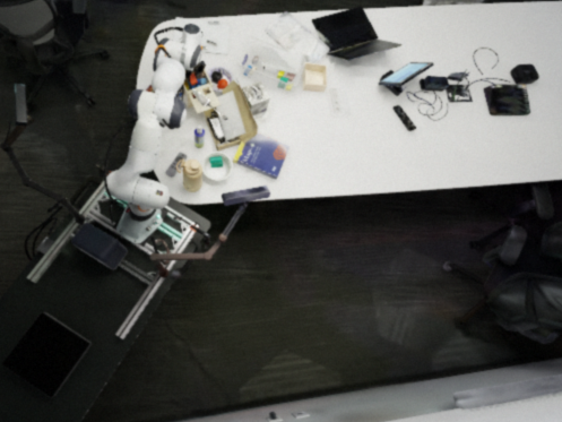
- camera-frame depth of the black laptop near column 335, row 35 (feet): 8.1
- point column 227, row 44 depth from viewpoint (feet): 7.7
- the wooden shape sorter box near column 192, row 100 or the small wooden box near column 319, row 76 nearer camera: wooden shape sorter box
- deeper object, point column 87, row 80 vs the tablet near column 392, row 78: point column 87, row 80
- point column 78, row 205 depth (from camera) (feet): 6.4
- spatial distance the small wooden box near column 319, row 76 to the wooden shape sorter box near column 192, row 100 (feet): 2.5
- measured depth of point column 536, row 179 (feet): 8.2
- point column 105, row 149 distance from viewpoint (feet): 9.3
